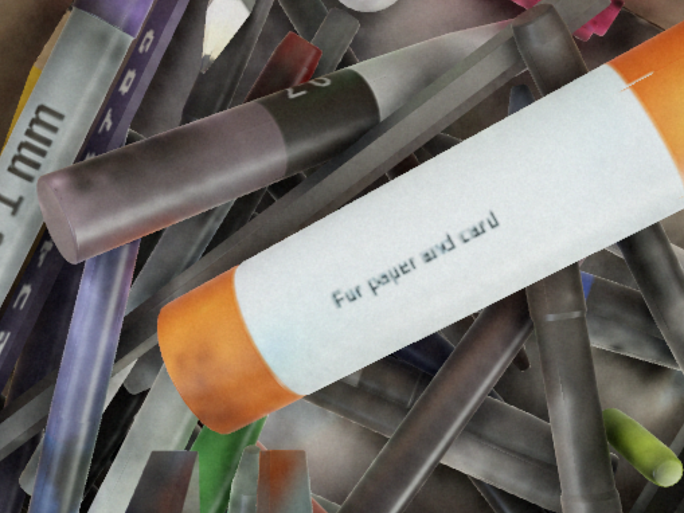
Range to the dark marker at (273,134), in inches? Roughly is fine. Around 6 in.
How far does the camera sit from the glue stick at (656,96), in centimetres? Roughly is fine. 12 cm.
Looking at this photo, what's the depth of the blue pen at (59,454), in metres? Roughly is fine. Approximately 0.15 m.
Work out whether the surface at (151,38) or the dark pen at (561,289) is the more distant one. The surface at (151,38) is further.
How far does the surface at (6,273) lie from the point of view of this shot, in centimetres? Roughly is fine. Roughly 15 cm from the viewpoint.
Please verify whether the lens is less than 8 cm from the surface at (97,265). No.
